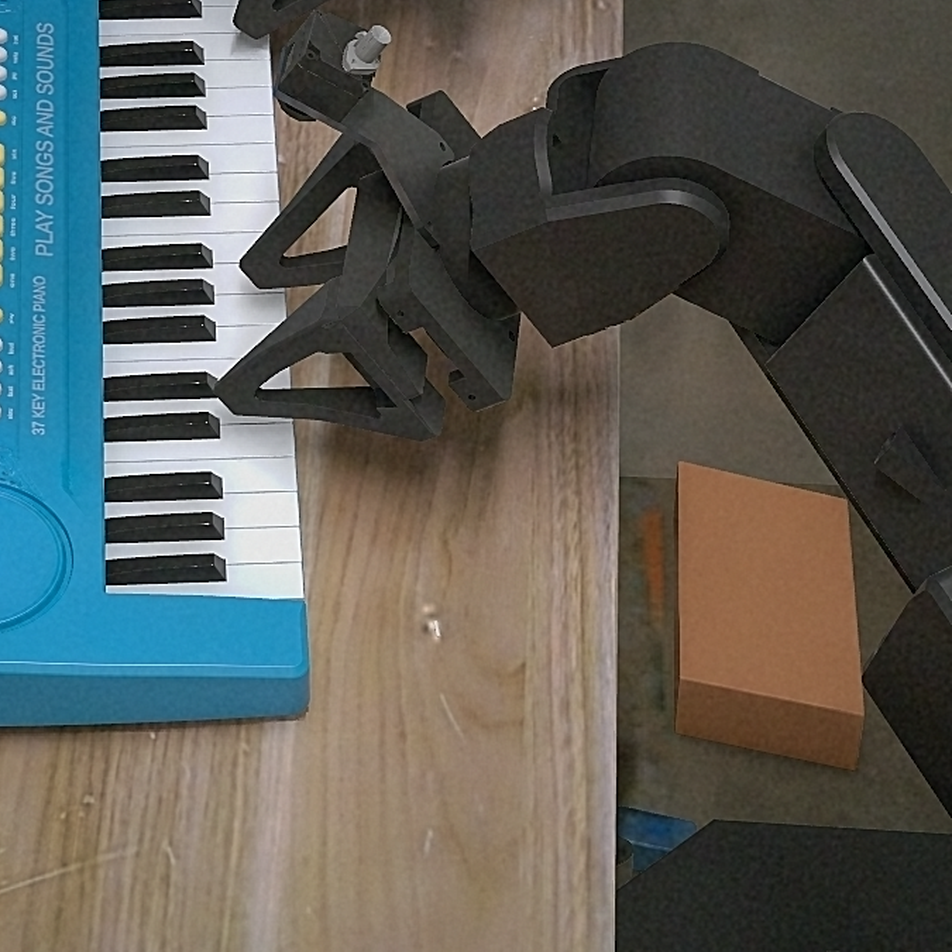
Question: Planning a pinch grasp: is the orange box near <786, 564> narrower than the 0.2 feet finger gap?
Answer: no

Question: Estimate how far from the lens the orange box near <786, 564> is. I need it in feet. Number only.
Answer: 7.5

